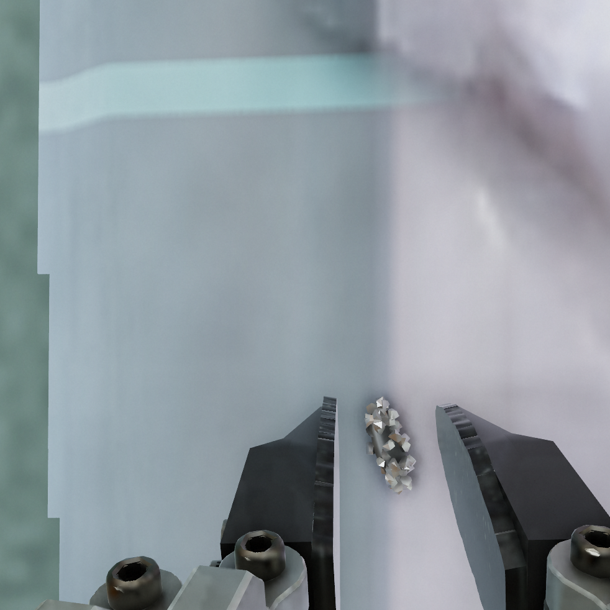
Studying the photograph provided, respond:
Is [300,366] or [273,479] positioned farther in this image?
[300,366]

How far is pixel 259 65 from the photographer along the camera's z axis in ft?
0.567

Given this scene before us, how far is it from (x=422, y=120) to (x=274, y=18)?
0.161ft

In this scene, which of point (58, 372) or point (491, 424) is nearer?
point (491, 424)

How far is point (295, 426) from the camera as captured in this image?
167 millimetres

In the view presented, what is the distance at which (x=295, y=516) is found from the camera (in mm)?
81

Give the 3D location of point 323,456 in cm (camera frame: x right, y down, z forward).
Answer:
(0.3, 2.3, 9.5)

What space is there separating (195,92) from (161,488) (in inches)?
4.21

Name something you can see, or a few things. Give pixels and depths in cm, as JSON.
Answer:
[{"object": "small silver ornament", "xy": [391, 437], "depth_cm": 16.2}]

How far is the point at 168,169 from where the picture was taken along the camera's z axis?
172 mm

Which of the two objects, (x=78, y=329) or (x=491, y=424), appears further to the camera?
(x=78, y=329)

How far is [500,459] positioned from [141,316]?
108 mm

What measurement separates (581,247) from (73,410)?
146mm

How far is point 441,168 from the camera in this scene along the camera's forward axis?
6.63 inches

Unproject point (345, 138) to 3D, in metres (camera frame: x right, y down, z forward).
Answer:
(0.011, -0.045, 0.171)

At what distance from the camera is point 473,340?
6.57 inches

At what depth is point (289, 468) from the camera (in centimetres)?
9.4

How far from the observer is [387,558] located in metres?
0.164
